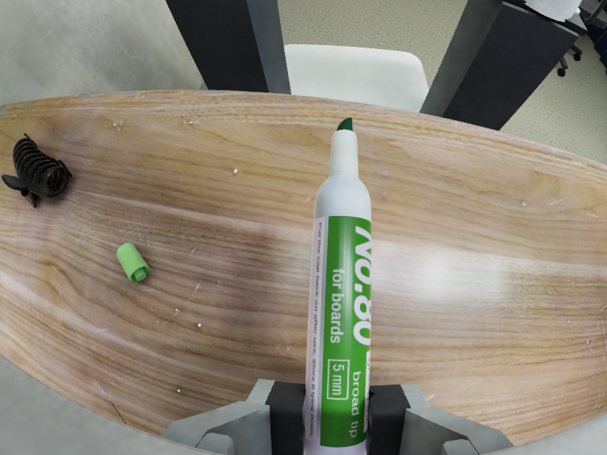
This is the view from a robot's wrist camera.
Q1. Please identify which of the spot at pixel (x=329, y=102) and the spot at pixel (x=368, y=89) is nearest the camera. Reply in plain English.
A1. The spot at pixel (x=329, y=102) is nearer the lens.

Q2. what is distance of the green marker cap located at (x=139, y=269) to the camera
(Unit: centimetres) Reply in plain English.
A2. The depth is 19.3 centimeters.

Q3. farther from camera: the spot at pixel (x=376, y=178) or the spot at pixel (x=515, y=58)? Reply in plain English.
A3. The spot at pixel (x=515, y=58) is further.

Q4. What is the true 3D distance from the spot at pixel (x=515, y=58) to the spot at pixel (x=329, y=102)? (Unit: centimetres) Reply in plain English.
A4. ~36.7 centimeters

Q5. Find the distance between the spot at pixel (x=244, y=83) and the camera. (Unit: centimetres) Reply in plain English.
A5. 55.6 centimeters, roughly.

Q6. I need the actual distance from the green marker cap located at (x=139, y=269) to the spot at pixel (x=376, y=178), not the on-screen one. (Unit: centimetres) Reply in plain English.
A6. I'd say 18.1 centimeters.

Q7. What's the range from the camera to the spot at pixel (x=485, y=289)? (Unit: centimetres) Reply in plain English.
A7. Looks like 18.1 centimeters.

